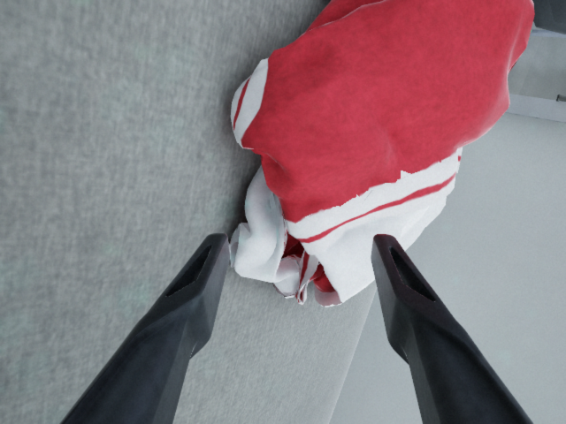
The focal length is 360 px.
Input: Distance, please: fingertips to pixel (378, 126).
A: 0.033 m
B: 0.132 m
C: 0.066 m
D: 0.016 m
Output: C
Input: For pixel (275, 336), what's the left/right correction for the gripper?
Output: left: 0.014 m
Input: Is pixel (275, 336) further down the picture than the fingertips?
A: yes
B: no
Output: A
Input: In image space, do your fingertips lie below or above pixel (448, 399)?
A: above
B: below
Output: A
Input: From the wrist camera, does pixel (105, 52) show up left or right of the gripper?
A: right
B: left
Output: B
